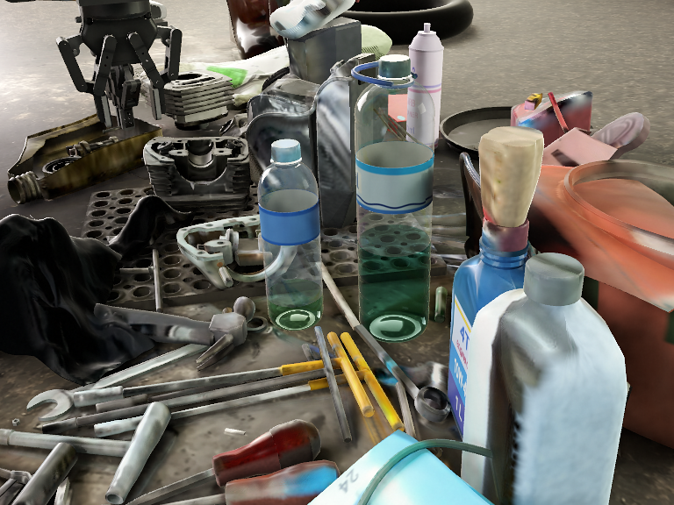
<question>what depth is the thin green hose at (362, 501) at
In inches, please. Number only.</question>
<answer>20.8</answer>
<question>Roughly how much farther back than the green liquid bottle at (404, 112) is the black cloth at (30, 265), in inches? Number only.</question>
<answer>4.6</answer>
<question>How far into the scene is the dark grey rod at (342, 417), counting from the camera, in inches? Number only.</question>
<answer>27.7</answer>
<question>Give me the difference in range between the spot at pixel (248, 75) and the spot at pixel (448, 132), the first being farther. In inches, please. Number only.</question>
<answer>8.7</answer>
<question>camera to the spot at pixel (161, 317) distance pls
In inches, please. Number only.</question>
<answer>33.0</answer>
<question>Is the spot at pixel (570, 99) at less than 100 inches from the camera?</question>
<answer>yes</answer>
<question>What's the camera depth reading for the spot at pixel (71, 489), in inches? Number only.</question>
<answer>25.6</answer>
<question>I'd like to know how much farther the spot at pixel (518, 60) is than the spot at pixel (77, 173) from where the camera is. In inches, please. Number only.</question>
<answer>27.3</answer>
